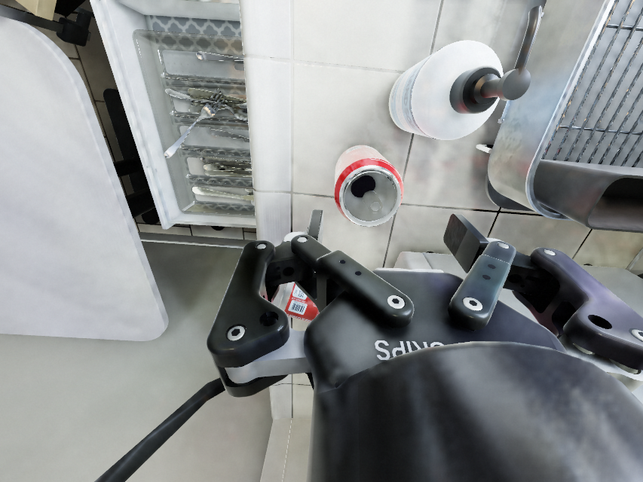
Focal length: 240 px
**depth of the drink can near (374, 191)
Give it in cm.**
Roughly 20.8 cm.

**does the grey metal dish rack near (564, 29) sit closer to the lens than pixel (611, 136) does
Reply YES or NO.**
YES.

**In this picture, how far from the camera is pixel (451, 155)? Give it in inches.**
Roughly 11.7 in.

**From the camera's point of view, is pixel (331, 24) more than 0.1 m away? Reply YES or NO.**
YES.

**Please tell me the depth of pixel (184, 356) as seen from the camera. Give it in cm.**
Roughly 78.8 cm.

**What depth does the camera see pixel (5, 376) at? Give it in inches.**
Roughly 28.8 in.

